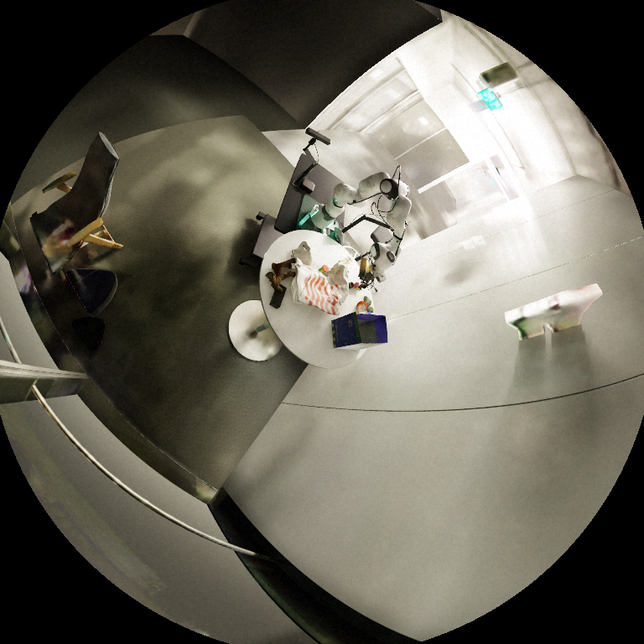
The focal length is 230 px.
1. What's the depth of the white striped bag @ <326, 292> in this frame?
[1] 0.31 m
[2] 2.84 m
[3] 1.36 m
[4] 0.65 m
[3]
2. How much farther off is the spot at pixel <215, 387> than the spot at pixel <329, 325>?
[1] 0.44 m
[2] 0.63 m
[1]
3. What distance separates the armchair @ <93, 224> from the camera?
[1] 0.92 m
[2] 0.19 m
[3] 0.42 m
[1]
